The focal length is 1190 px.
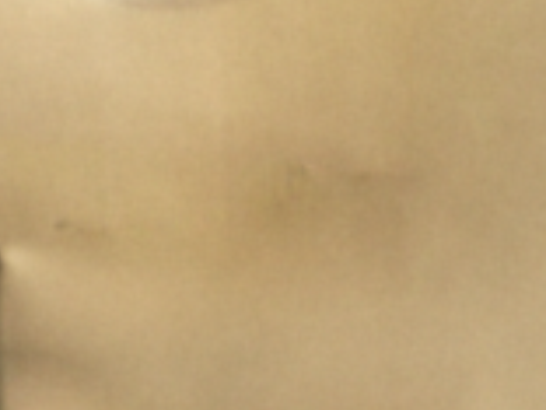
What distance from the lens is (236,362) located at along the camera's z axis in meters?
0.31

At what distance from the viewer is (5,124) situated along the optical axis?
284 millimetres

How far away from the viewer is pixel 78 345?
30.8cm

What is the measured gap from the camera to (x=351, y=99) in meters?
0.28

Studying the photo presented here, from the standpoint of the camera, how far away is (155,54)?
0.905 ft

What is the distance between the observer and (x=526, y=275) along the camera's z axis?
29.5 cm

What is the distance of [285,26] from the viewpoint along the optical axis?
27.2 cm

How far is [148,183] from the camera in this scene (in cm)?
28.9

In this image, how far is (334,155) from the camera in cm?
28.4
